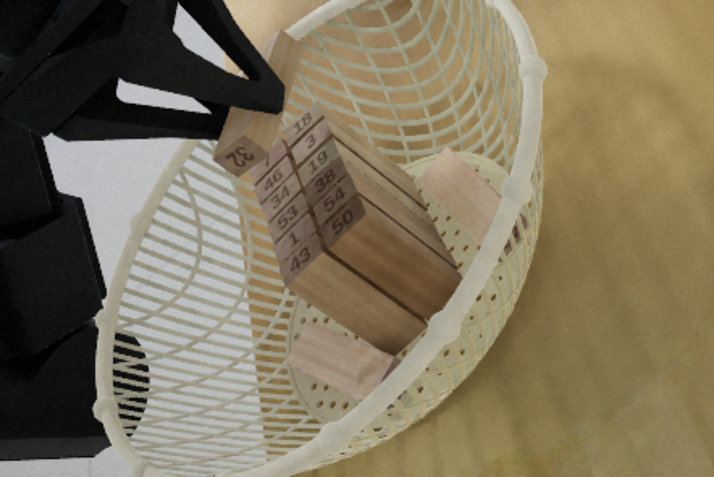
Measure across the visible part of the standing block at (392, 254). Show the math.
Physical span ≈ 2.4 cm
Opposite edges: (373, 281), (408, 234)
Apparent span = sqrt((408 - 373)^2 + (281 - 234)^2) = 59 px
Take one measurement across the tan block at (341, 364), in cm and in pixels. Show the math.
Physical span ≈ 2.2 cm
Opposite edges: (331, 386), (354, 339)
Apparent span = sqrt((354 - 331)^2 + (386 - 339)^2) = 52 px
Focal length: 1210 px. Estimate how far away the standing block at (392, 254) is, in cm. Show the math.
Distance = focal length * physical span / apparent span = 1210 * 2.4 / 59 = 49.2 cm
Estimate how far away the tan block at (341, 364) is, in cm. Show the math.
Distance = focal length * physical span / apparent span = 1210 * 2.2 / 52 = 51.2 cm
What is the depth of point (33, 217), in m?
0.763
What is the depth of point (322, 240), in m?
0.487
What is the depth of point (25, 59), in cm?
42.5
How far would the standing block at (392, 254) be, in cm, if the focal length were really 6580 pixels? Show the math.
Distance = focal length * physical span / apparent span = 6580 * 2.4 / 59 = 267.7 cm
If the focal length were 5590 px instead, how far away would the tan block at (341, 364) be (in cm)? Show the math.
Distance = focal length * physical span / apparent span = 5590 * 2.2 / 52 = 236.5 cm
